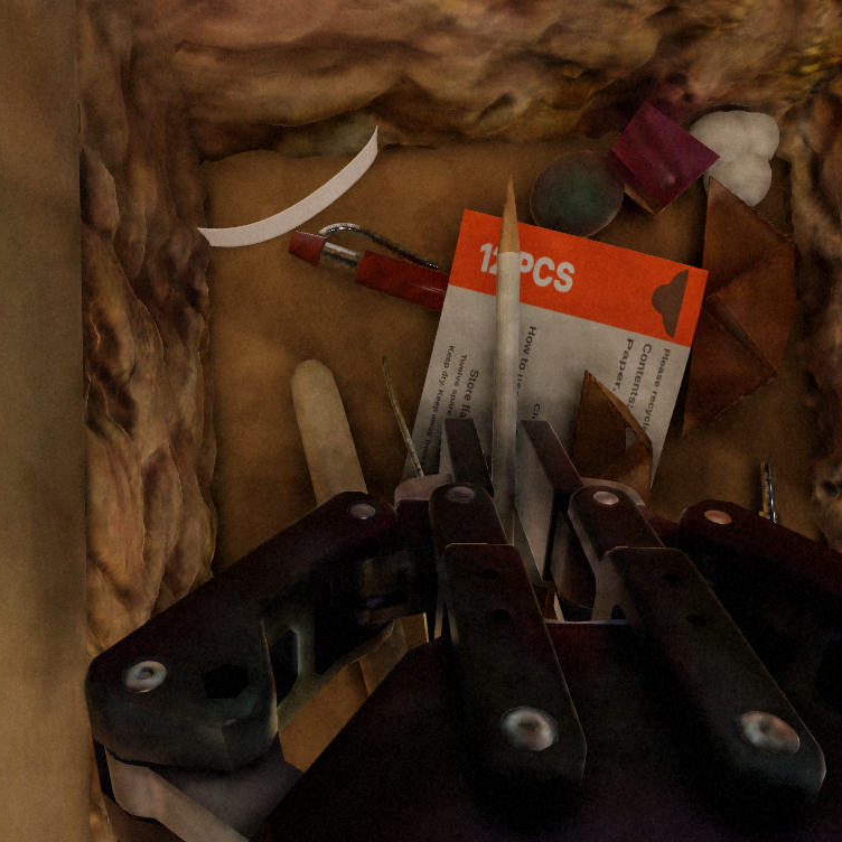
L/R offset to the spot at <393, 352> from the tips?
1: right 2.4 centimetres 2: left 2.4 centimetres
2
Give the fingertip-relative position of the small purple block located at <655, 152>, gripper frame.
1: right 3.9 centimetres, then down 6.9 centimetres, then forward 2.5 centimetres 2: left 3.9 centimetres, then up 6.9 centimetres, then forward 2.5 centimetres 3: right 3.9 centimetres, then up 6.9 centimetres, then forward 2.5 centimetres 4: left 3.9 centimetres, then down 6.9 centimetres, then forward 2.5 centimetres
3
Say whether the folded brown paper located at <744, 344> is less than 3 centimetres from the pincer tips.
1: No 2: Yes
1
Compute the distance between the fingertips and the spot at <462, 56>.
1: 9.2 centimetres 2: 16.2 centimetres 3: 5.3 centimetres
1
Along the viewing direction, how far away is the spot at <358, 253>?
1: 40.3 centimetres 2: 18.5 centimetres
2
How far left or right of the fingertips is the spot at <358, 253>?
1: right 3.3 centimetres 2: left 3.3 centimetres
2
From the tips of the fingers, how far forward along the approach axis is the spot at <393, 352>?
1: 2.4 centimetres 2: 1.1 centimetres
1
